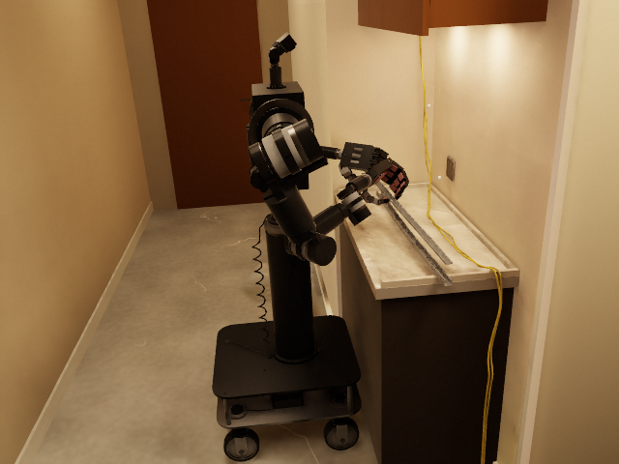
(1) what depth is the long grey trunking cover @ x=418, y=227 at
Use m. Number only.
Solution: 2.02
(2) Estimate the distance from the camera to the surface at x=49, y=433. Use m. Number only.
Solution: 2.57
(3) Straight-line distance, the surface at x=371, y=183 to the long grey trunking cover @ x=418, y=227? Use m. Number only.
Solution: 0.28
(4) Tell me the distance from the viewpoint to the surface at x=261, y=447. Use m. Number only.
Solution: 2.42
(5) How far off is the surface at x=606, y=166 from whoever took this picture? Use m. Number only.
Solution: 1.54
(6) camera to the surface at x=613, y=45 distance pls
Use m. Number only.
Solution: 1.42
